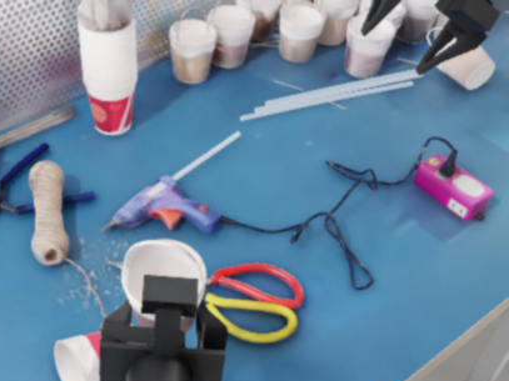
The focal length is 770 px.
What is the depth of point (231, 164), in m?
1.082
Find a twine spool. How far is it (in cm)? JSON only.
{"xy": [58, 244], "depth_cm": 91.3}
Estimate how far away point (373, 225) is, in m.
1.015
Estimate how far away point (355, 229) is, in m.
1.008
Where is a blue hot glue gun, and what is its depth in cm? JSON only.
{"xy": [169, 202], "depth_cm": 99.4}
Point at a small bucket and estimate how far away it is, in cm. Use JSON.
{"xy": [191, 46], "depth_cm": 114.2}
